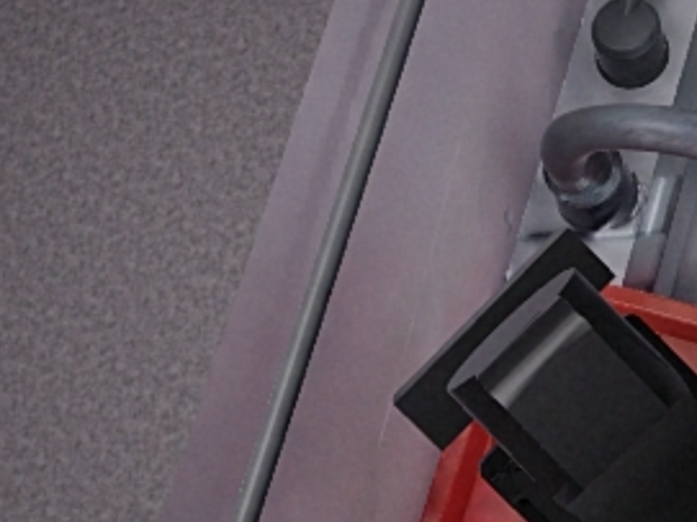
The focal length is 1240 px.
Pixel (x=649, y=307) and pixel (x=654, y=479): which of them is farther from the lens? Answer: pixel (x=649, y=307)
Pixel (x=621, y=423) and the tap knob at (x=636, y=39): which of them is farther from the lens? Answer: the tap knob at (x=636, y=39)
Pixel (x=657, y=320) and pixel (x=682, y=402): which of them is farther from the lens? Answer: pixel (x=657, y=320)
